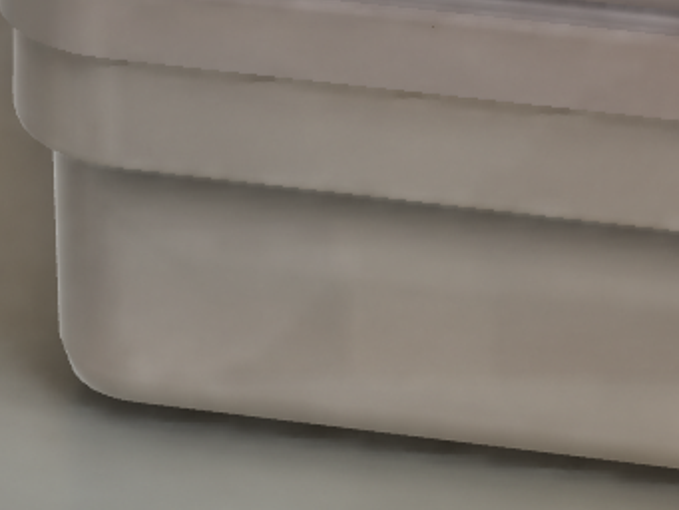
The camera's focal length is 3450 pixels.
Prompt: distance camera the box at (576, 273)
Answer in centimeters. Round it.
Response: 66 centimeters

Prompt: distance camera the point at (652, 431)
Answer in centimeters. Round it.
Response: 67 centimeters

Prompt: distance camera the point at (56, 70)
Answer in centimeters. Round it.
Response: 66 centimeters

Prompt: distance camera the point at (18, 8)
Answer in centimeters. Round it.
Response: 66 centimeters

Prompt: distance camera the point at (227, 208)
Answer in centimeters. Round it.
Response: 67 centimeters

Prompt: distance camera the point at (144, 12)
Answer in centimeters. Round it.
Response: 64 centimeters

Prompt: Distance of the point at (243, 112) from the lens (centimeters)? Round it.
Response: 65 centimeters

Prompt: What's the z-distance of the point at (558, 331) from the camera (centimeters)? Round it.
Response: 67 centimeters

